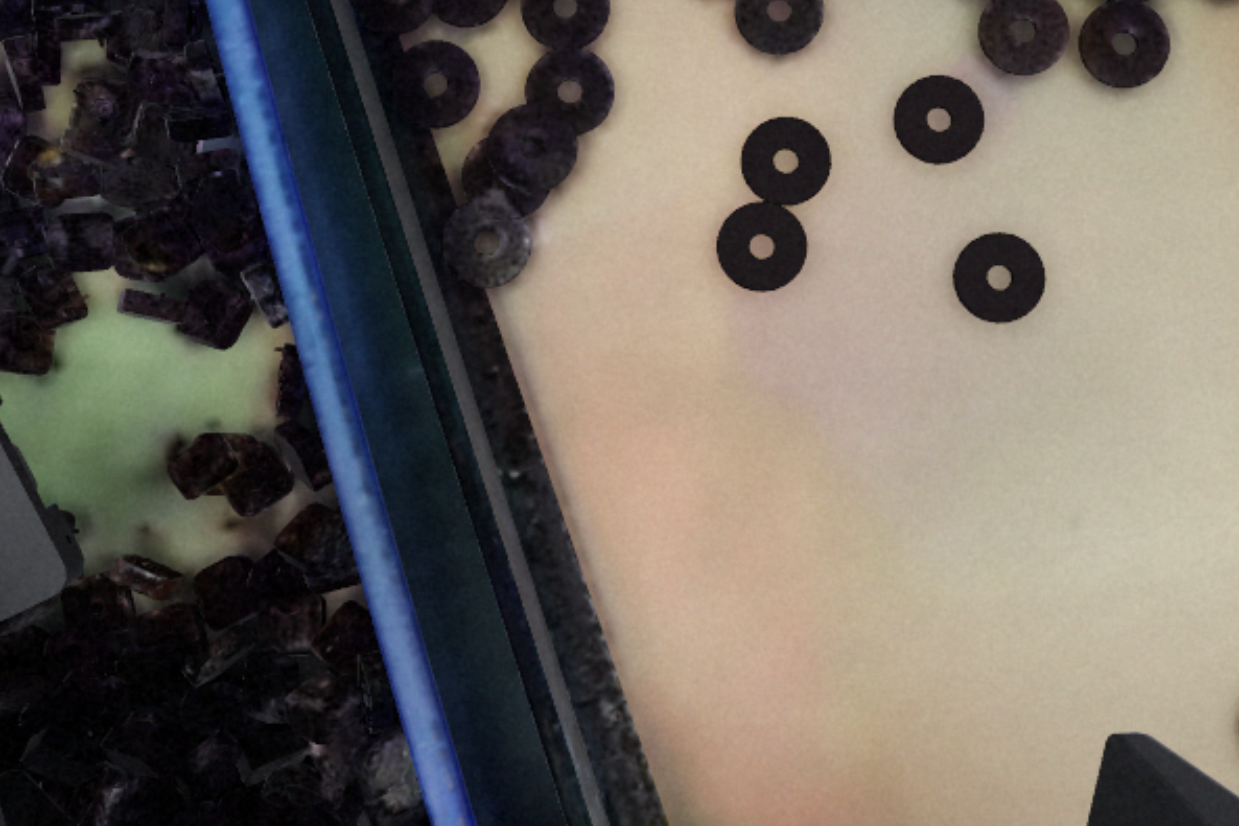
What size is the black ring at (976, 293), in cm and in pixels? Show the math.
True span ≈ 2.9 cm
Edges: (958, 257), (1040, 298)
Span in the image = √((1040 − 958)² + (298 − 257)²) = 92 px
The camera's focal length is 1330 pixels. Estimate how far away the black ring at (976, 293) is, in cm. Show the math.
Depth = focal length × true span ÷ span in the image = 1330 × 2.9 ÷ 92 = 41.9 cm
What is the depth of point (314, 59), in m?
0.448
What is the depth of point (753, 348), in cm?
42.8
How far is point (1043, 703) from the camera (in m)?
0.417
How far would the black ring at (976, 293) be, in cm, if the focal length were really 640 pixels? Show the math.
Depth = focal length × true span ÷ span in the image = 640 × 2.9 ÷ 92 = 20.2 cm
